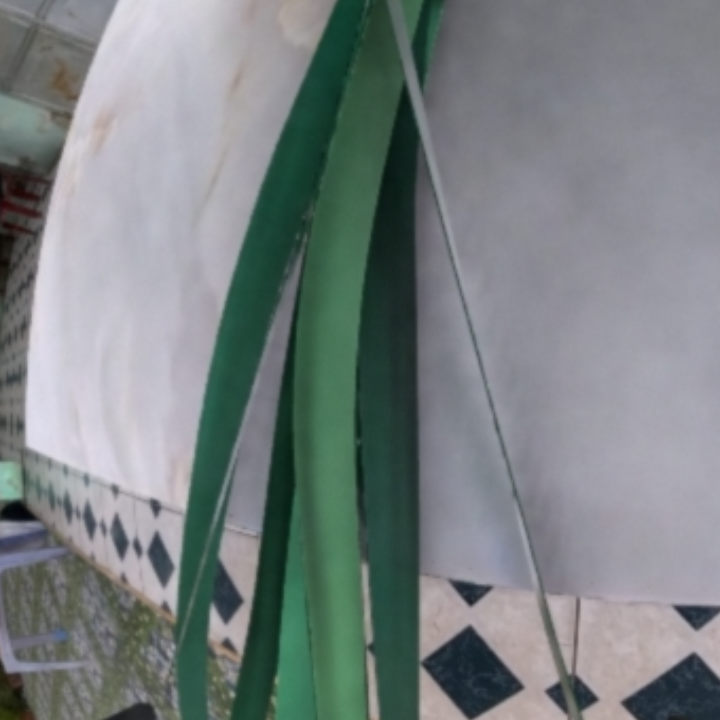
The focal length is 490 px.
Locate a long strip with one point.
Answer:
(397, 646)

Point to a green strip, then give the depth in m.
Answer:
(339, 653), 0.103 m

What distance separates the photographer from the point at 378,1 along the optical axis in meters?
0.113

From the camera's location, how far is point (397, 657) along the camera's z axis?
110 mm

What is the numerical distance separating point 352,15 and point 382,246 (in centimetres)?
8.8

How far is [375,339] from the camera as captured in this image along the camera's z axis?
11.7 cm

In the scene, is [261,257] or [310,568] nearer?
[310,568]

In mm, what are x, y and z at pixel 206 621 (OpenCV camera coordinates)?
(-66, 106, 176)

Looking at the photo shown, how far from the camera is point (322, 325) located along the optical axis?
0.353 feet

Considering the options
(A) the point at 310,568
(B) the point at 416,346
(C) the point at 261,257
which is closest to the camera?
(A) the point at 310,568

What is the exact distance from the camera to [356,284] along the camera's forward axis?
113 millimetres

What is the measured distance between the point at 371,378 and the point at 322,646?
6.5cm

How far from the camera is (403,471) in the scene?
11.7cm

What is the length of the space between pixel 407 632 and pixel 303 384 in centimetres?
7.0

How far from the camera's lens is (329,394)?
0.108m

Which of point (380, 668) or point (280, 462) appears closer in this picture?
point (380, 668)

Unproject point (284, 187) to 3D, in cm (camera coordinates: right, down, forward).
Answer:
(-2.4, -5.3, 14.4)

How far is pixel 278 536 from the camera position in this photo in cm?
14.9
